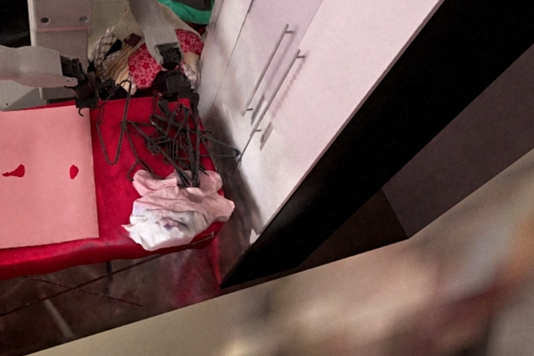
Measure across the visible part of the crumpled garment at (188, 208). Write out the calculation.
Actual size ≈ 35.2 cm
Opposite edges: (133, 210), (234, 208)
Size in pixels = √((234 - 133)² + (210 - 208)²) = 101 px
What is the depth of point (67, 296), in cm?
230.2
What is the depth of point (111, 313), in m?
2.312
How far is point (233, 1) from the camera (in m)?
1.822
